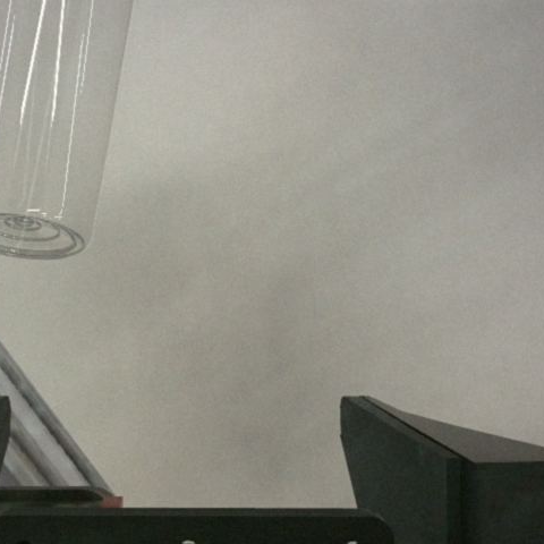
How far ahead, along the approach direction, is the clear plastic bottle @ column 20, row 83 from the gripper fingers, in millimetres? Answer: 46 mm.
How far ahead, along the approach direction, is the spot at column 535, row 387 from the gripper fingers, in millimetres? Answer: 130 mm.
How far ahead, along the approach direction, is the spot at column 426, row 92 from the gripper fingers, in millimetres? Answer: 89 mm.
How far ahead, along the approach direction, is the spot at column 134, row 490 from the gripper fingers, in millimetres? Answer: 170 mm.
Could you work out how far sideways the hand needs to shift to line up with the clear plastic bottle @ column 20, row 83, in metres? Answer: Left: 0.054 m.
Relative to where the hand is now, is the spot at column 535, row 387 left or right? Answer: Right.
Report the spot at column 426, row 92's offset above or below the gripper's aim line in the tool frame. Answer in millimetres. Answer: Up: 128 mm.
